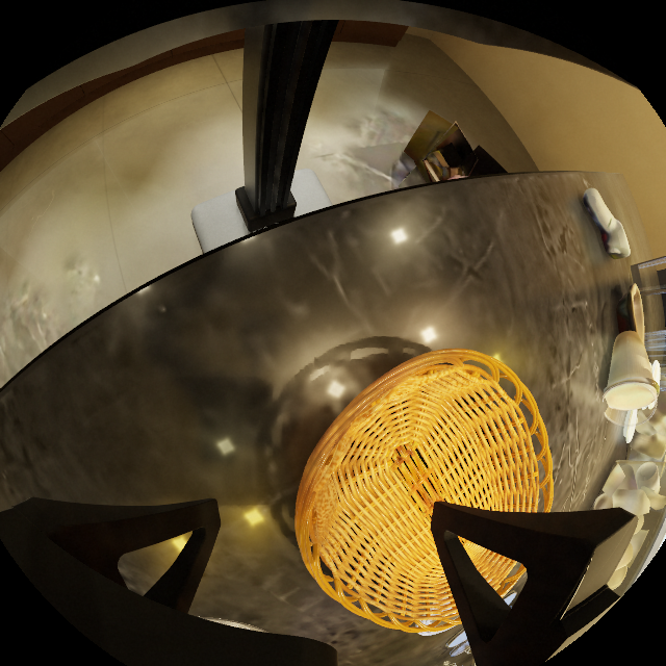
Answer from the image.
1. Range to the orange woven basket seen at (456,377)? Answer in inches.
4.9 inches
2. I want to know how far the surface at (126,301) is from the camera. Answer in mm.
116 millimeters
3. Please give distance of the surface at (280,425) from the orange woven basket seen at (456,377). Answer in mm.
94 millimeters
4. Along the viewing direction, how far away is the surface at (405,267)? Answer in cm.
15.9 centimeters
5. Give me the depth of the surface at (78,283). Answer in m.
0.768 meters
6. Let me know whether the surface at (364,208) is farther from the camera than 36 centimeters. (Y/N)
N
